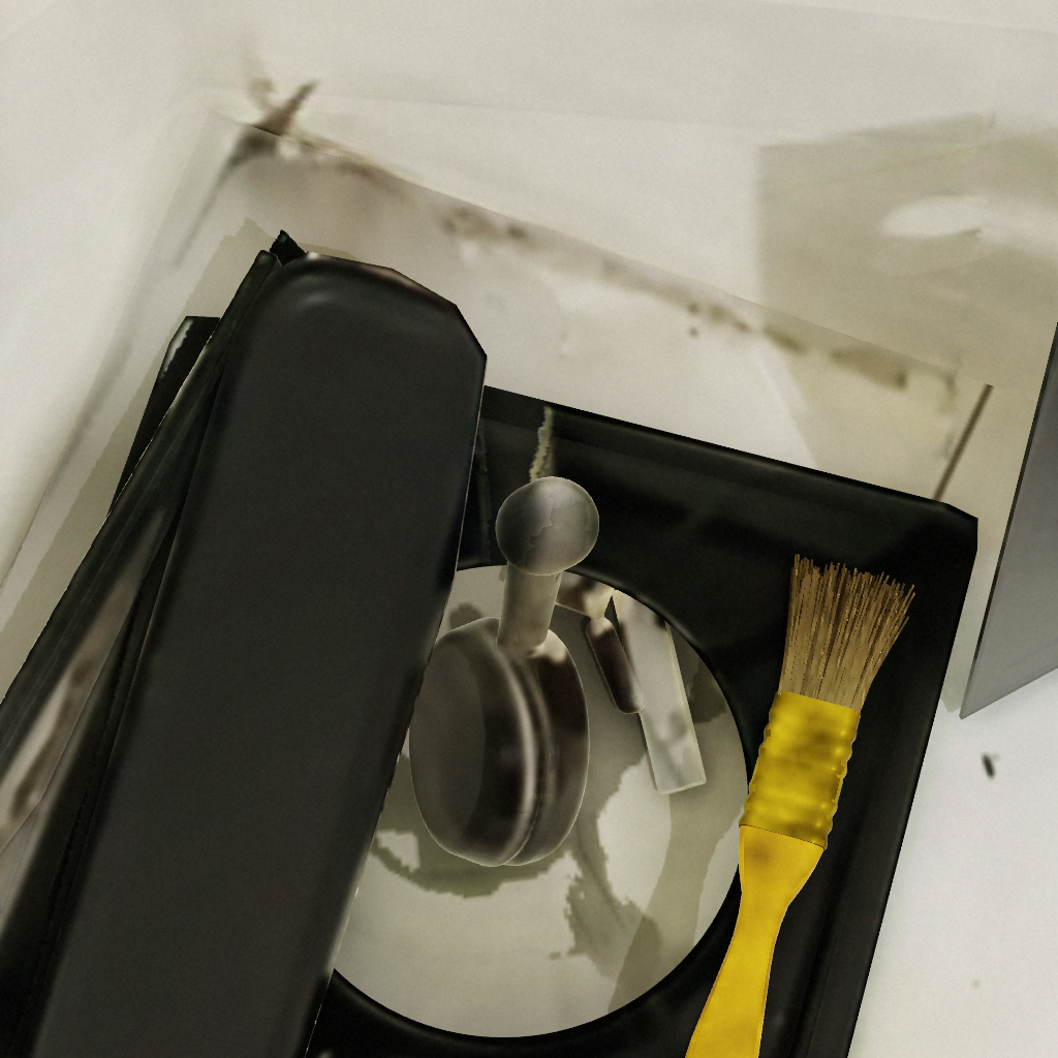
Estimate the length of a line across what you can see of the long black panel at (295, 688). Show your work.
Physical size ≈ 6.7 cm
Opposite edges: (143, 644), (410, 722)
Size in pixels = √((410 − 143)² + (722 − 644)²) = 278 px
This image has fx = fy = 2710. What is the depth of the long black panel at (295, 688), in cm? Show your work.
Distance from the camera = focal length × physical size / size in pixels = 2710 × 6.7 / 278 = 65.3 cm
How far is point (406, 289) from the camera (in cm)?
66.3
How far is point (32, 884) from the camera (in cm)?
64.0
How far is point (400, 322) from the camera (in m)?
0.66
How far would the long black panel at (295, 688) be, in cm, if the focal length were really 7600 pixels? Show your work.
Distance from the camera = focal length × physical size / size in pixels = 7600 × 6.7 / 278 = 183.2 cm
